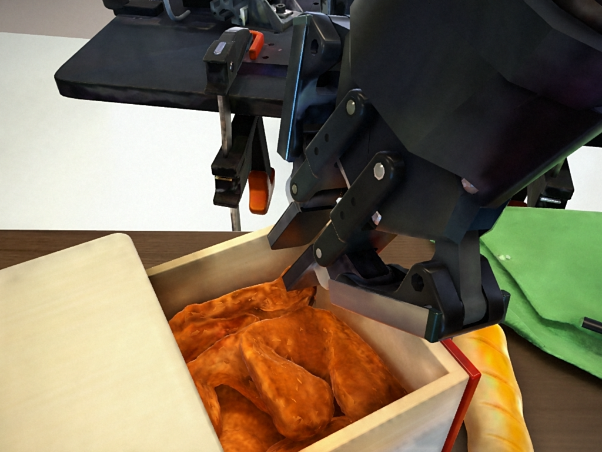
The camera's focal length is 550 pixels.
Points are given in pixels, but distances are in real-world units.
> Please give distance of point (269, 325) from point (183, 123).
Approx. 1718mm
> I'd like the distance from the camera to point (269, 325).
Approx. 252mm
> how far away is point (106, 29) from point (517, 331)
Approx. 463mm
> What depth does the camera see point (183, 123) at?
Approx. 1878mm
